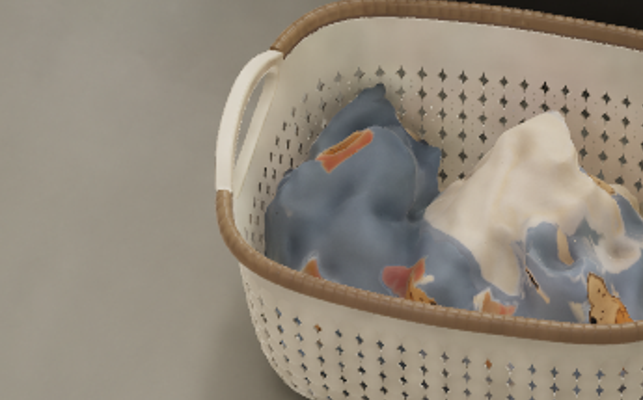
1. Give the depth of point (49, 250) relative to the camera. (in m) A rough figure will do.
From the lens, point (49, 250) is about 2.0 m away.
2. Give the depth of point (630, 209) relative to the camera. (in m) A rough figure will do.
From the lens, point (630, 209) is about 1.9 m away.
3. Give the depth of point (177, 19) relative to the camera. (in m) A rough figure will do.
From the lens, point (177, 19) is about 2.1 m away.
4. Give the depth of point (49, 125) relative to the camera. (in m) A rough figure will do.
From the lens, point (49, 125) is about 2.1 m away.
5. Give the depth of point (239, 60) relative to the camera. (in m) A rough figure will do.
From the lens, point (239, 60) is about 2.1 m away.
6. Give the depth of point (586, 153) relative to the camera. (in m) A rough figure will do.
From the lens, point (586, 153) is about 2.1 m away.
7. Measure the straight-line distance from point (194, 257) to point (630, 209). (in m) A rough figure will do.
The Euclidean distance from point (194, 257) to point (630, 209) measures 0.3 m.
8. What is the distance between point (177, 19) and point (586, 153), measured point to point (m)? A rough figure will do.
A straight line from point (177, 19) to point (586, 153) would be 0.3 m long.
